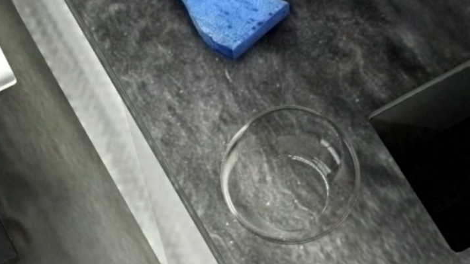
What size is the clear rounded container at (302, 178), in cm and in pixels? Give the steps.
Actual size ~ 11.6 cm
Edges: (241, 225), (339, 127)
Size in the image = sqrt((339 - 241)**2 + (225 - 127)**2) = 139 px
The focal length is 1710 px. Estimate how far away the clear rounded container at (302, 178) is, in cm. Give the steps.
Distance = focal length * actual size / size in the image = 1710 * 11.6 / 139 = 142.7 cm
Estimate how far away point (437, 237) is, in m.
1.471
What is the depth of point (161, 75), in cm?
154.9
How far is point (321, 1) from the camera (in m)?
1.558
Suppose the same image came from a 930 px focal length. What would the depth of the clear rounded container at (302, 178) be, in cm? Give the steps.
Distance = focal length * actual size / size in the image = 930 * 11.6 / 139 = 77.6 cm
